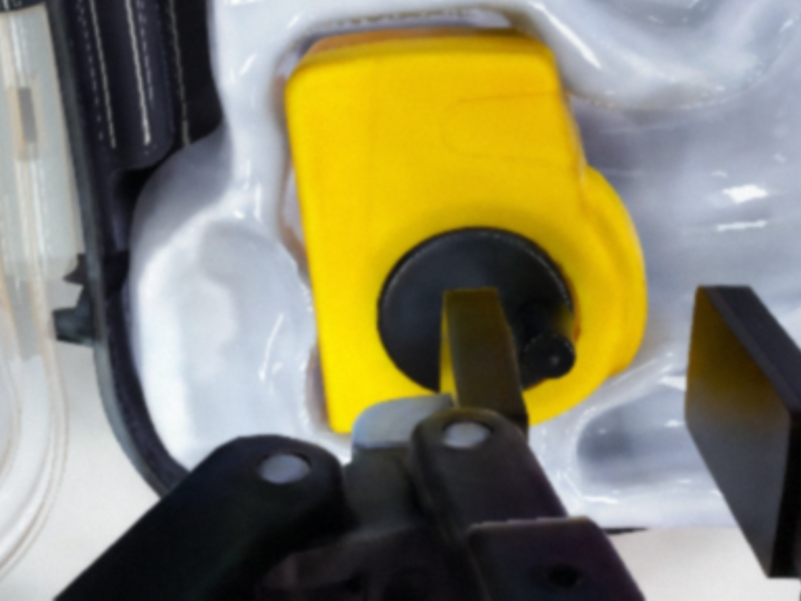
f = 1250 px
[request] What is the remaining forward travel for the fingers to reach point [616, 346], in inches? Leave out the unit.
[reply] 0.8
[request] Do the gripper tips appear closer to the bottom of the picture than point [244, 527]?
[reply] no
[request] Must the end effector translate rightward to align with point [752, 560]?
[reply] yes
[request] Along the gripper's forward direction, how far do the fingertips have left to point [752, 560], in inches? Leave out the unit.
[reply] 3.2
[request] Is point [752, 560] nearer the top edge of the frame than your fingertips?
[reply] no
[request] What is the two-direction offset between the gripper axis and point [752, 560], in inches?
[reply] right 2.3 / down 3.6
